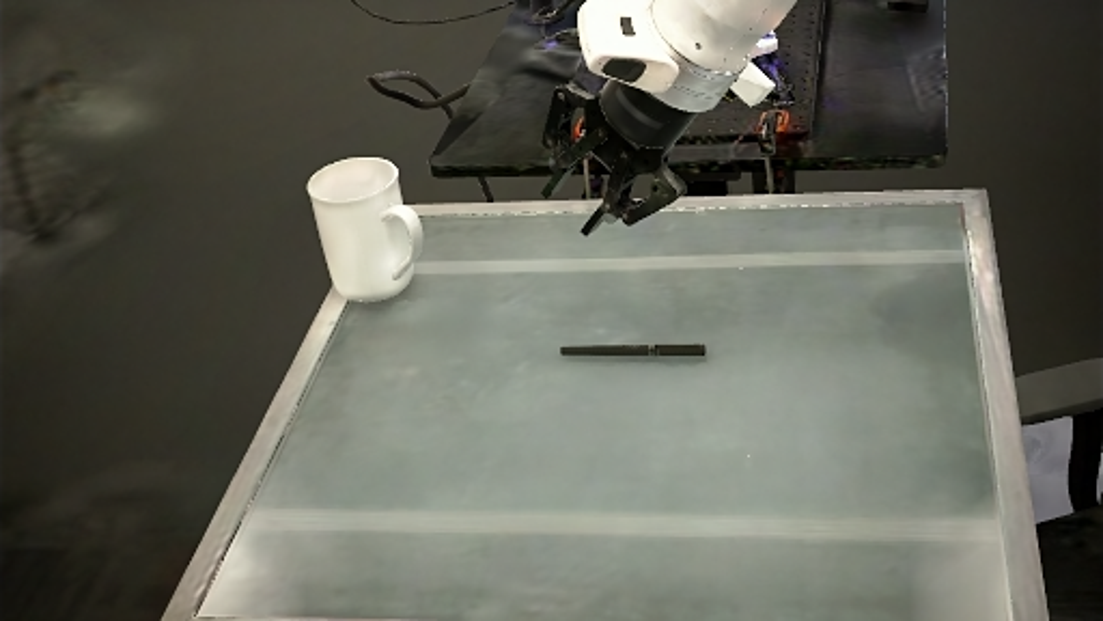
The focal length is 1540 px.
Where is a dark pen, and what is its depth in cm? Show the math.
Pixel: (587, 348)
Edges: (560, 350), (648, 350)
Span in pixels = 648 − 560 = 88 px
Real span ≈ 8.2 cm
Depth = focal length × real span ÷ span in pixels = 1540 × 8.2 ÷ 88 = 143.5 cm
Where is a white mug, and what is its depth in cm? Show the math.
Pixel: (365, 255)
Edges: (352, 157), (387, 299)
Span in pixels = √((387 − 352)² + (299 − 157)²) = 146 px
Real span ≈ 14.6 cm
Depth = focal length × real span ÷ span in pixels = 1540 × 14.6 ÷ 146 = 154.0 cm
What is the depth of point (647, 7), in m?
1.207
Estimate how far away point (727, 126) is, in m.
1.782
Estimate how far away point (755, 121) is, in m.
1.782
